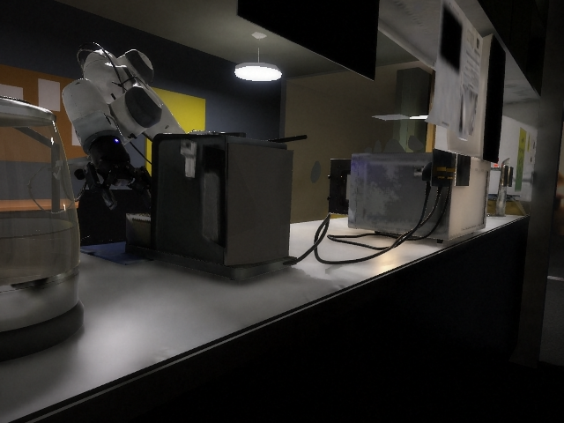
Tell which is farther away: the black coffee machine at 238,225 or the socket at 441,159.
socket
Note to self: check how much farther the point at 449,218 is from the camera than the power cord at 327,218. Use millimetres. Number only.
320
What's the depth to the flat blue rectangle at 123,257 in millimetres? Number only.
782
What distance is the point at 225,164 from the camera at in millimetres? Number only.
654
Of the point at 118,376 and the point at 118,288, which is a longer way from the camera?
point at 118,288
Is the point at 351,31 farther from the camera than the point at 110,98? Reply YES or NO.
NO
